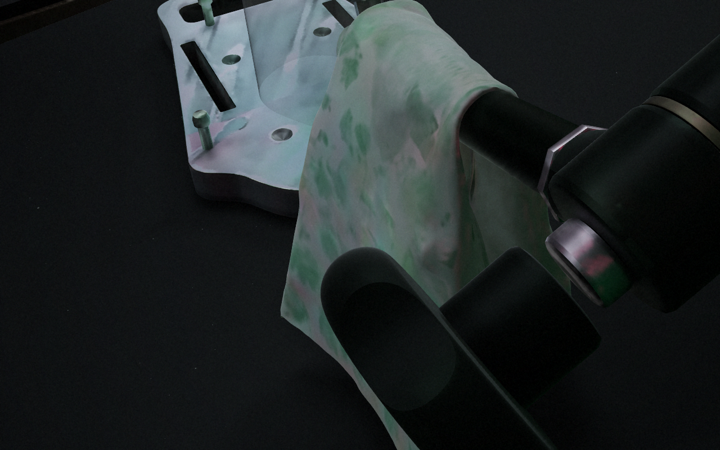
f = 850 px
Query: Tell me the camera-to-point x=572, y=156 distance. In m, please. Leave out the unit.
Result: 0.197
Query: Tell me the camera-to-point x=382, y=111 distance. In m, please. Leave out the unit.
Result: 0.303
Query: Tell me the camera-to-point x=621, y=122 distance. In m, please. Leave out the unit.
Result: 0.181
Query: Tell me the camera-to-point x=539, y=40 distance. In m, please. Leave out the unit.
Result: 0.626
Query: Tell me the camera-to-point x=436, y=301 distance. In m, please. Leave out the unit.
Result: 0.295
